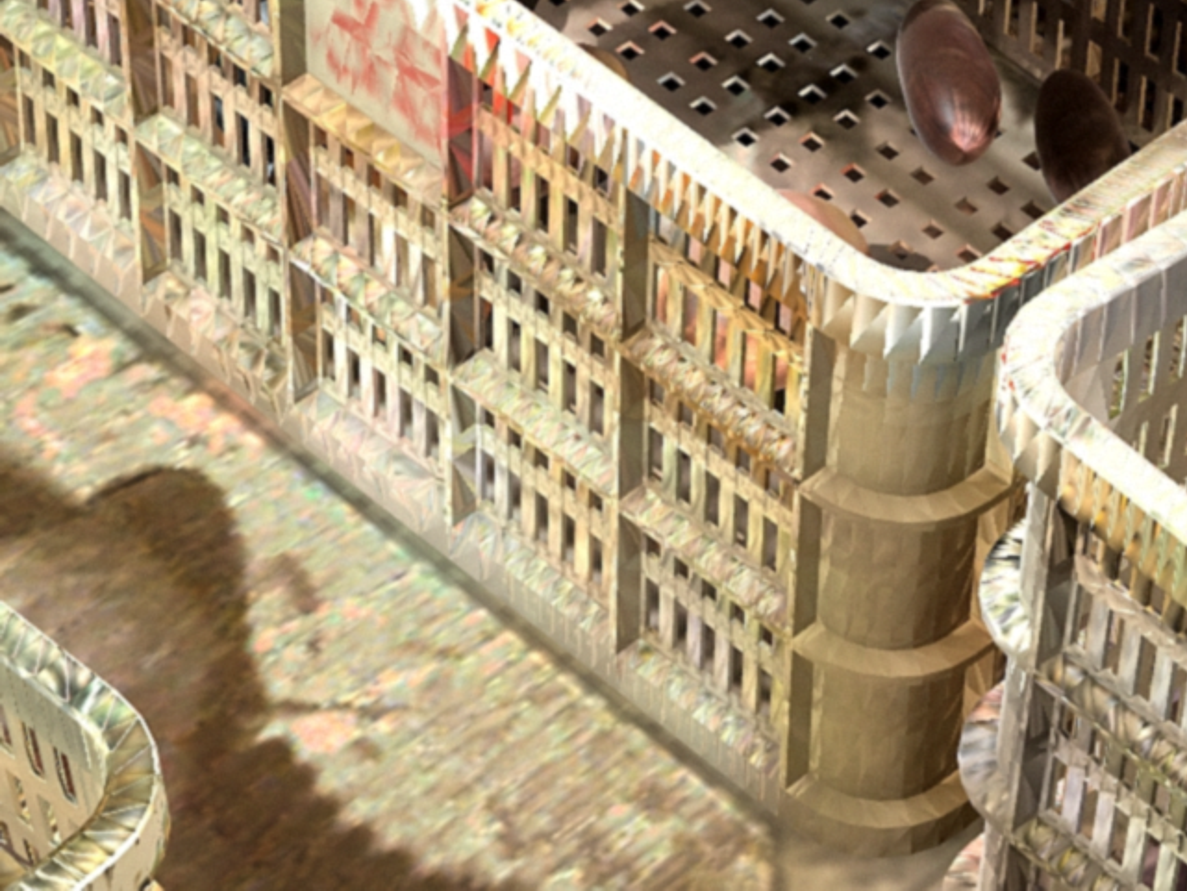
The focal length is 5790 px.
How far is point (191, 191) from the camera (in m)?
2.15
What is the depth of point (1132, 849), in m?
1.87
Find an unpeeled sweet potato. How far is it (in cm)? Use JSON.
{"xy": [956, 91], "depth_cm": 222.3}
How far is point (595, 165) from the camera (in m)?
1.93
